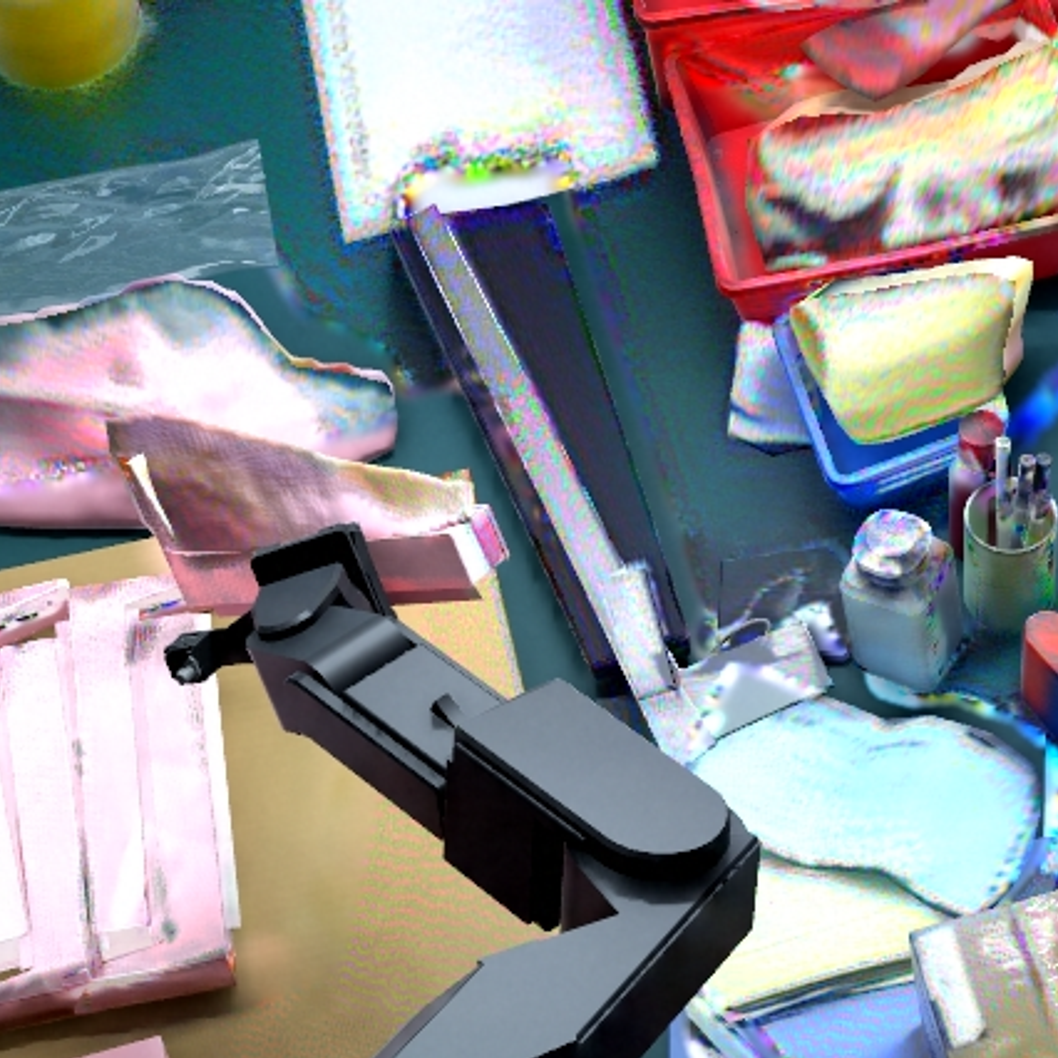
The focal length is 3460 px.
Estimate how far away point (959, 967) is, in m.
2.163
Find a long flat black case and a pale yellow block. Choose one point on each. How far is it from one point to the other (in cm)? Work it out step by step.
Long flat black case: at (552, 363), depth ≈ 261.3 cm
Pale yellow block: at (964, 339), depth ≈ 250.8 cm
Offset across the image ≈ 30.0 cm
Depth offset = 261.3 − 250.8 = 10.5 cm
Straight-line distance = √(offset across the image² + depth offset²) = √(30.0² + 10.5²) = 31.8 cm
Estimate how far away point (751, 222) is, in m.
2.677
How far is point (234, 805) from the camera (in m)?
2.353
